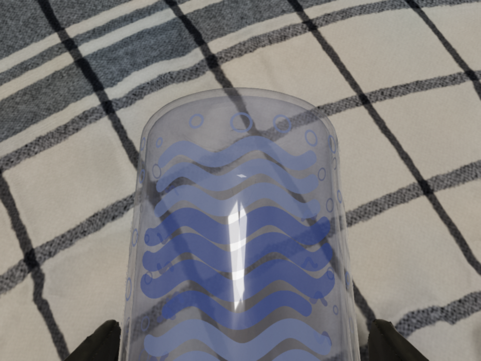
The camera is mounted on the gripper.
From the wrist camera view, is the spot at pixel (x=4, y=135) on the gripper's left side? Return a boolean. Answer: true
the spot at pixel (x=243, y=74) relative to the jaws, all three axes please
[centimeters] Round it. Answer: 0 to the left; 7 up; 11 forward
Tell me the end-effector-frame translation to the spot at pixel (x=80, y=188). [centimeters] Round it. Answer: 8 to the left; 2 up; 6 forward
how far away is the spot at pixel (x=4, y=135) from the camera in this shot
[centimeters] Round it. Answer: 15
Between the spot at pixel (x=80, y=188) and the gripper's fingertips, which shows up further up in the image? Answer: the spot at pixel (x=80, y=188)
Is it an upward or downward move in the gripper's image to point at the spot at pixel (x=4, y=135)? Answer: up
